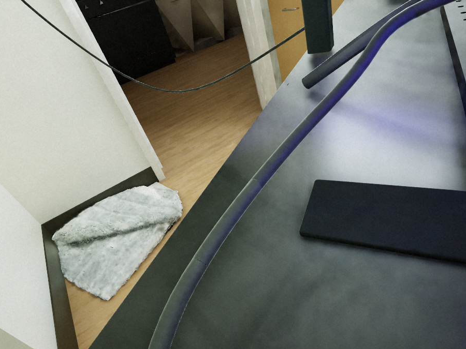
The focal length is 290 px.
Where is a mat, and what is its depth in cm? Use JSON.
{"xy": [100, 246], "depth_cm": 131.0}
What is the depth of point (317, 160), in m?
0.17
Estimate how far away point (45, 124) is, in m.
1.24
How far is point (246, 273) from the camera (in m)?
0.12
